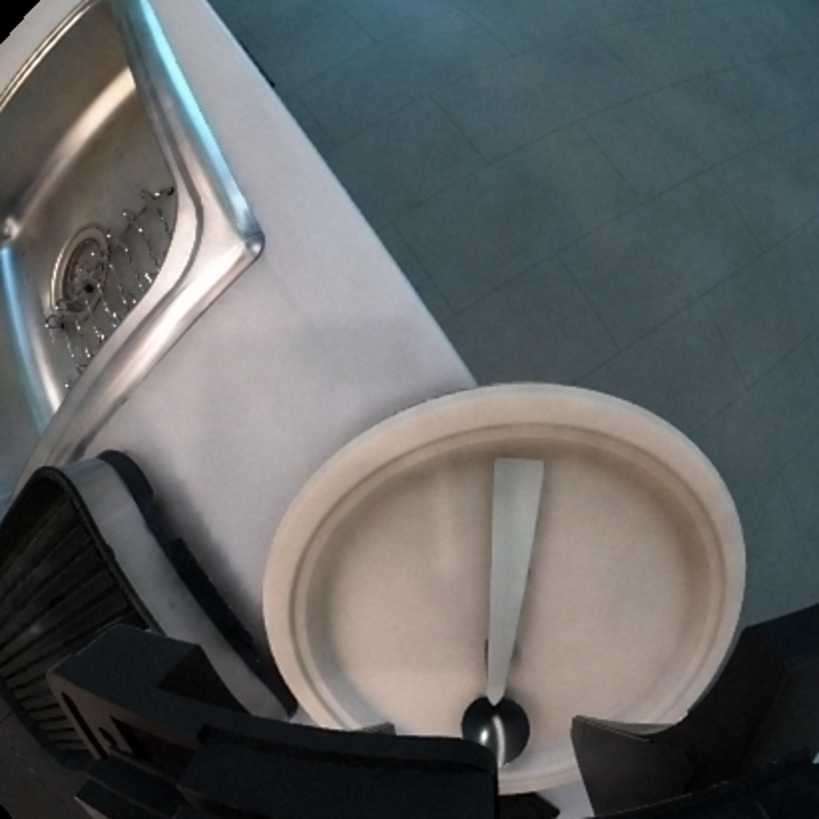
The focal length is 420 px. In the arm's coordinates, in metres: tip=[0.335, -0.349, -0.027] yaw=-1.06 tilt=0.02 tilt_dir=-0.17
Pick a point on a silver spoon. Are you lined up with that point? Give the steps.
Silver spoon: at (517, 535)
Where the gripper would land: (480, 654)
Offset right in the image ≈ 0.018 m
Offset up in the image ≈ 0.062 m
Image right, in the arm's axes = (cos(yaw), sin(yaw)) = (cos(-1.06), sin(-1.06)) = (0.489, -0.872)
Image up, in the arm's axes = (-sin(yaw), cos(yaw)) = (0.872, 0.489)
Move = offset right · image right + offset up · image up = 0.018 · (0.489, -0.872) + 0.062 · (0.872, 0.489) = (0.063, 0.015) m
Target = tip + move = (0.335, -0.349) + (0.063, 0.015) = (0.398, -0.334) m
Length of the move = √(0.063² + 0.015²) = 0.065 m
Lined up (within 0.02 m)? 0.065 ≥ 0.02, so no
